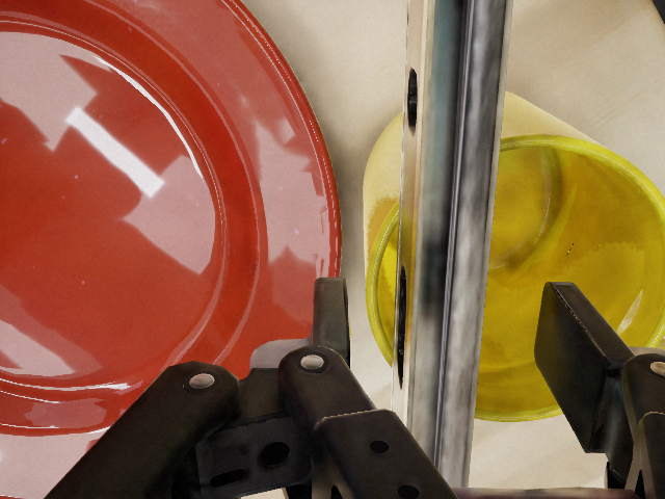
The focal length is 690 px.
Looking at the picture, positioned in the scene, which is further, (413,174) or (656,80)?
(656,80)

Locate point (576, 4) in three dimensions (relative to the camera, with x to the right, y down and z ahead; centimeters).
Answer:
(9.1, -9.1, 25.6)

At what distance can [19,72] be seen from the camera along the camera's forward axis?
0.264 m

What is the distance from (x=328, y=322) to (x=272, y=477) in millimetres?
33

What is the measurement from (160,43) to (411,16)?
0.125 metres

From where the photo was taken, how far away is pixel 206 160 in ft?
0.906

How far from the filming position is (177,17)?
0.789 ft

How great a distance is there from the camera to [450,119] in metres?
0.133

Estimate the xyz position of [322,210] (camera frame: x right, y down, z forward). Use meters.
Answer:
(-0.004, -0.015, 0.261)

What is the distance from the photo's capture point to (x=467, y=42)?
12.8 cm

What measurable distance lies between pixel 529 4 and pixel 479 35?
0.483ft

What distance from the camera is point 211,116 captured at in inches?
10.24

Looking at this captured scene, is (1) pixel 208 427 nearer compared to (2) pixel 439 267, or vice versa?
(1) pixel 208 427

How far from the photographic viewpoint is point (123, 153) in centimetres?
27.5

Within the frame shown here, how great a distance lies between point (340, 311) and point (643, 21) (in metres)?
0.190

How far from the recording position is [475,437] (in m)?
0.330

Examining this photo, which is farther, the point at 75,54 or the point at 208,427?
the point at 75,54
